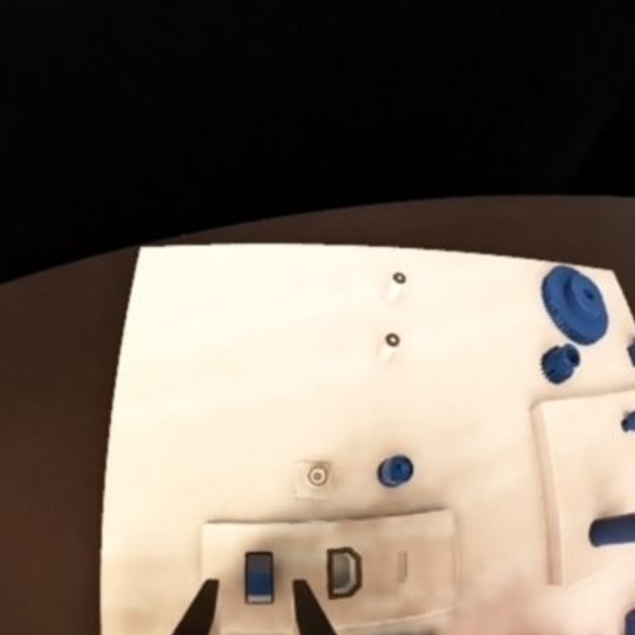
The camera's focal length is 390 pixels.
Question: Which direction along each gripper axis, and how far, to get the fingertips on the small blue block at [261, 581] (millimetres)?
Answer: It's 1 mm right, 27 mm down and 19 mm forward.

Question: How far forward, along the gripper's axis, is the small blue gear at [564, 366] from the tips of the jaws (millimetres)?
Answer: Roughly 96 mm ahead of the tips.

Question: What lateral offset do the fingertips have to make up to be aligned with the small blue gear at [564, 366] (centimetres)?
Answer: It's 17.9 cm right.

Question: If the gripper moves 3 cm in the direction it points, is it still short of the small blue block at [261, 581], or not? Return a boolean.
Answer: False

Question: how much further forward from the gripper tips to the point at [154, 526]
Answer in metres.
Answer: Around 0.051 m forward.

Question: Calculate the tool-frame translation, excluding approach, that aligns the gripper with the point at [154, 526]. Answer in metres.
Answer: The sideways and vertical offset from the gripper's axis to the point at [154, 526] is 0.049 m left and 0.033 m down.

